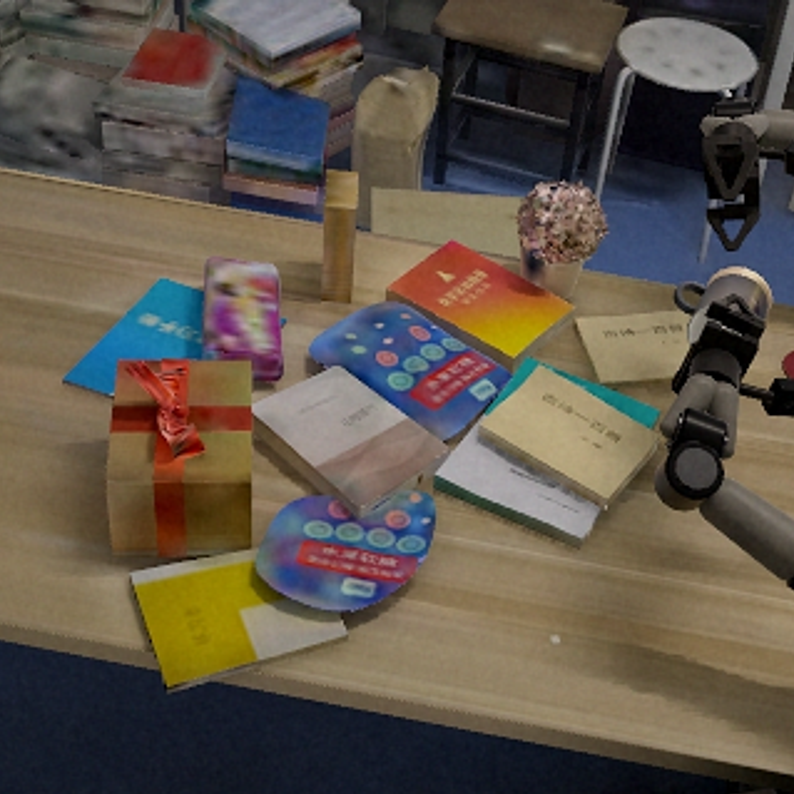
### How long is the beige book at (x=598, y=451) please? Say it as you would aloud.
Twenty centimetres.

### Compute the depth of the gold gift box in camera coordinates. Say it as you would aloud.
One hundred fifty-eight centimetres.

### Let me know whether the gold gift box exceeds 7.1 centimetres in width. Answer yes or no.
Yes.

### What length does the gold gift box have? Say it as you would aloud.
Twenty-four centimetres.

